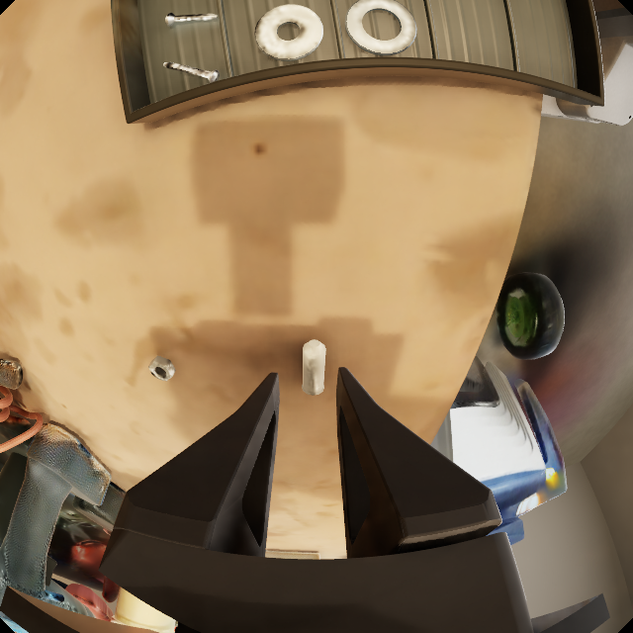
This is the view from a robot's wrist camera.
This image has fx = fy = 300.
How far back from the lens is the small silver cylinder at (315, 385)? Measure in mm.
124 mm from the camera.
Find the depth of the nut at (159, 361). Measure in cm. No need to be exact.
Maybe 13 cm.
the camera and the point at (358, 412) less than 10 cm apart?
yes
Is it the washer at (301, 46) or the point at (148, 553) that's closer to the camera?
It looks like the point at (148, 553) is nearer.
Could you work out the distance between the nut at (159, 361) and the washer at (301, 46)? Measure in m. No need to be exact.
0.13 m
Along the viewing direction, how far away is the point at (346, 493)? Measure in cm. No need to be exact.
Roughly 9 cm.
